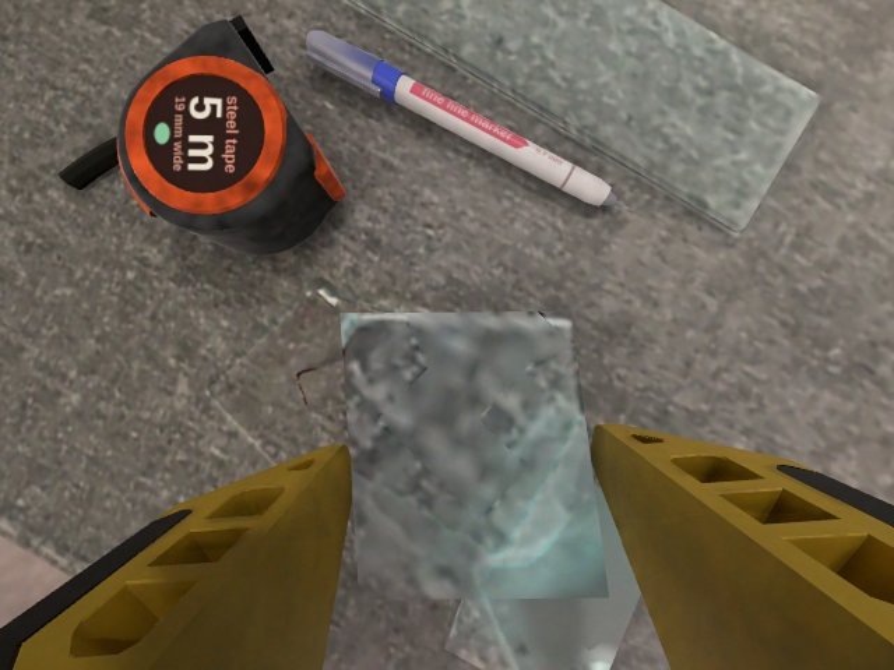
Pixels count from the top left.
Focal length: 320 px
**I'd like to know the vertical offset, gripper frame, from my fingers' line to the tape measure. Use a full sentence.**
In gripper coordinates, the vertical delta from the gripper's pointing axis to the tape measure is 2.6 inches up.

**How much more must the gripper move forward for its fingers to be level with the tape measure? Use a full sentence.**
The approach depth from the fingertips to the tape measure is about 1.8 inches.

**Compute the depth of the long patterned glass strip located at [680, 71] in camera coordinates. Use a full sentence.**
The distance from the camera to the long patterned glass strip comes out to 5.3 inches.

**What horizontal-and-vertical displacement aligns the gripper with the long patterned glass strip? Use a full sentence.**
You point straight at the long patterned glass strip after moving 3.6 inches right and 4.2 inches up.

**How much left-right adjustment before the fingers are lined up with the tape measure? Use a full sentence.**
I need to move sideways to line up with the tape measure, and the move is 2.7 inches left.

